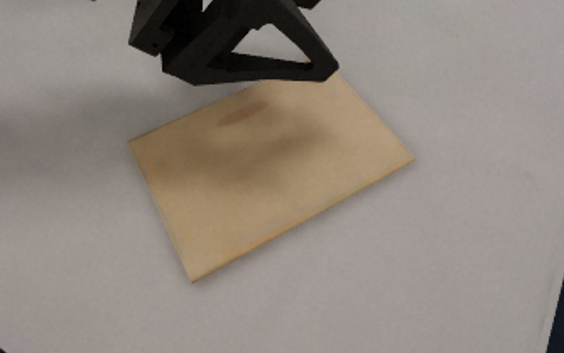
Query: The tan rectangular card at (208, 186) is how far from the camera? (Unit: centimetres) Tell me briefly.
Result: 29.6 centimetres.
Query: Along the viewing direction, how far away is the spot at (434, 21)? (Unit: centimetres) Tell me briefly.
Result: Looks like 36.1 centimetres.
Query: What's the depth to the spot at (191, 98)? (Unit: centimetres) Tell me briefly.
Result: Depth: 33.9 centimetres.
